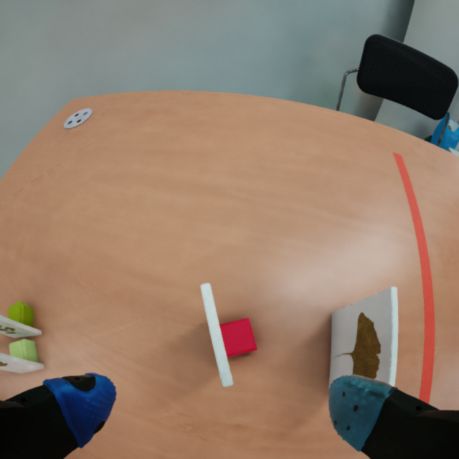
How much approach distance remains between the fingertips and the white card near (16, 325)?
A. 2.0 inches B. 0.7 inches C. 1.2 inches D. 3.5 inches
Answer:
D
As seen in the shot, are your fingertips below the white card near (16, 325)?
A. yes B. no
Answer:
A
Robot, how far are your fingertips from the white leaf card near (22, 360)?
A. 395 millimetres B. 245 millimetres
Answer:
B
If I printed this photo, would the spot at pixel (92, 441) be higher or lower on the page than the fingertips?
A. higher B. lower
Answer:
B
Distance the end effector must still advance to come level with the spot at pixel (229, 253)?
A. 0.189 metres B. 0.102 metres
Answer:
A
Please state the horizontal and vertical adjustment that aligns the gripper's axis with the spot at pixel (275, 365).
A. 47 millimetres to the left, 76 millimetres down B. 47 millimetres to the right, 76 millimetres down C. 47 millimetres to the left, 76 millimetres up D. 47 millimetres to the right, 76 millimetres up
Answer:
B
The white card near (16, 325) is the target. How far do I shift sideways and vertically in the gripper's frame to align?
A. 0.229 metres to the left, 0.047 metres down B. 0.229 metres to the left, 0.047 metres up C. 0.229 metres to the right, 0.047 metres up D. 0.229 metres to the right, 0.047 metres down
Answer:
A
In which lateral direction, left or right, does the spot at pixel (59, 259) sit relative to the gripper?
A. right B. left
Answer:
B
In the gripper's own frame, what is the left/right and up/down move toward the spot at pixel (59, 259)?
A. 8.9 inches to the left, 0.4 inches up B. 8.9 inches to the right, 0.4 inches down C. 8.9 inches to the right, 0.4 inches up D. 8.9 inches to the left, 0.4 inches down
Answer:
A
